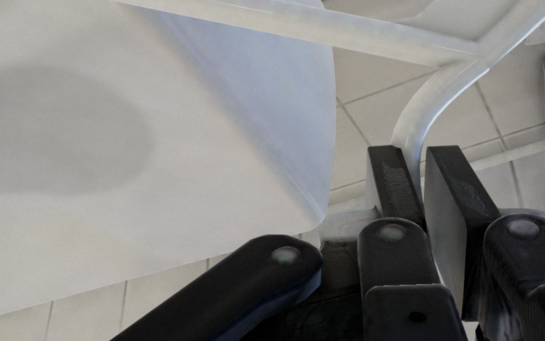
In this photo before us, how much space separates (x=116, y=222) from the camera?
0.436 m

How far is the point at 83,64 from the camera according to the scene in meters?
0.335

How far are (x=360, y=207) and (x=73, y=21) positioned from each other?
19.26 inches

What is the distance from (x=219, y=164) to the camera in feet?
1.290

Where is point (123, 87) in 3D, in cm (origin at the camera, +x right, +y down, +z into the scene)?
(-6.8, -3.8, 34.7)

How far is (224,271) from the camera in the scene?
117 millimetres

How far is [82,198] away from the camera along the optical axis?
0.418 meters

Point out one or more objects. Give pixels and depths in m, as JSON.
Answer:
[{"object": "white coat hanger", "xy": [459, 8], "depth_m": 0.167}]

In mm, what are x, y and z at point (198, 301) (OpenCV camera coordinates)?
(-11, 19, 110)

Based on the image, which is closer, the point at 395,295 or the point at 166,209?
the point at 395,295

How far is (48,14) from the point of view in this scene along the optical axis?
12.23 inches

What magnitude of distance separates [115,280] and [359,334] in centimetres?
38.0

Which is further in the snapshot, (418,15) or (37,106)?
(37,106)

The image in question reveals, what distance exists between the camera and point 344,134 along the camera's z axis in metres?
0.688

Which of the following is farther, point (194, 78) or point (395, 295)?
point (194, 78)

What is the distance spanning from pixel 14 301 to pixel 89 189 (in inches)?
5.61

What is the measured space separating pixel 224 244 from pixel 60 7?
0.190m

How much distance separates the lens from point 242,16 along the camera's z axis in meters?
0.168
